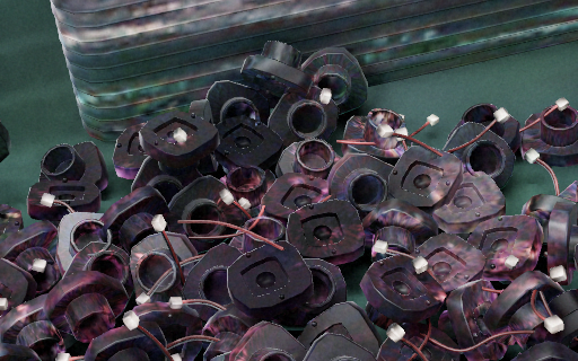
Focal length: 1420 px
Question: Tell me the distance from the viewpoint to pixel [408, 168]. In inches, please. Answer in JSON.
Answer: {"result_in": 19.6}

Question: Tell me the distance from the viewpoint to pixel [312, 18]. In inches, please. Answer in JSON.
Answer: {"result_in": 21.0}

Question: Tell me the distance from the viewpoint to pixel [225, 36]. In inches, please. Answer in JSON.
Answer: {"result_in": 20.9}

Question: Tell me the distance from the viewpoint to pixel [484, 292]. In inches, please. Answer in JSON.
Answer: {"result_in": 17.8}

